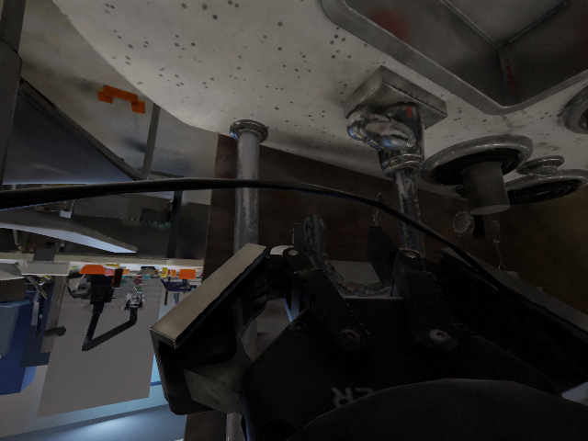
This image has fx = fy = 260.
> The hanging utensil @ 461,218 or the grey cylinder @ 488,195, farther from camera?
The hanging utensil
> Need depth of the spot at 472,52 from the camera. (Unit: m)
Approx. 0.246 meters
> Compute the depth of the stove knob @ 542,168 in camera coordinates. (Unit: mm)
Approx. 377 millimeters
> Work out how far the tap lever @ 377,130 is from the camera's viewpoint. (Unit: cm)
Approx. 19.5 centimeters
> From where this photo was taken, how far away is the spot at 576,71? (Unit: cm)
Approx. 22.6 centimeters
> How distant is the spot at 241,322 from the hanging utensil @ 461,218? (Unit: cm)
Approx. 43.0 centimeters
